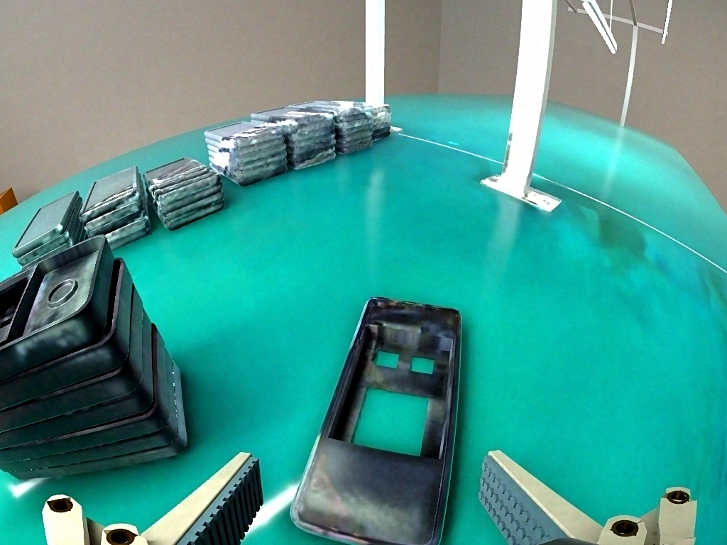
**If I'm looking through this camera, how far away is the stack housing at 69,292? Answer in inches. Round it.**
Close to 3 in.

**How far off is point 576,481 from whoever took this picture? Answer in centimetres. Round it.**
Maybe 10 cm.

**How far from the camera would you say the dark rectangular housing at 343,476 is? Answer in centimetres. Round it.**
About 10 cm from the camera.

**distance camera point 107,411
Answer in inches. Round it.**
Looks like 3 in.

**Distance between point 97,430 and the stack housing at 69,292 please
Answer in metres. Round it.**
About 0.05 m, straight-line.

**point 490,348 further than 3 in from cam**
yes

